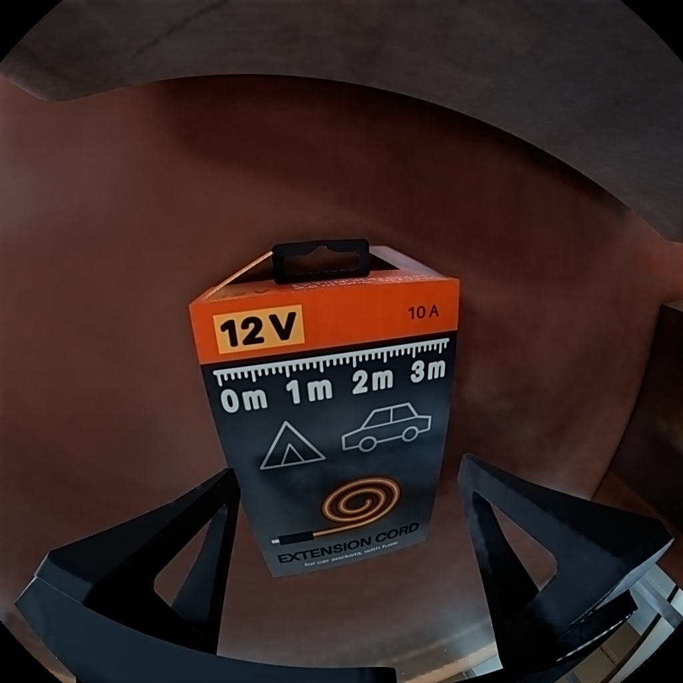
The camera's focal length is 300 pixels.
By my estimate, pixel [597, 233] is 20 cm from the camera.
Straight-line distance, pixel [395, 156] to the extension cord box at [320, 400]: 13 cm.
Along the camera's viewing axis, the extension cord box at [320, 400] is 12 cm out.
When pixel [559, 327] and pixel [395, 156] are compared by camera distance, the farther is pixel [559, 327].
The range from the camera to pixel [94, 487] is 15 cm.
The picture puts pixel [246, 608] at a depth of 23 cm.
The picture puts pixel [645, 320] at a depth of 28 cm.
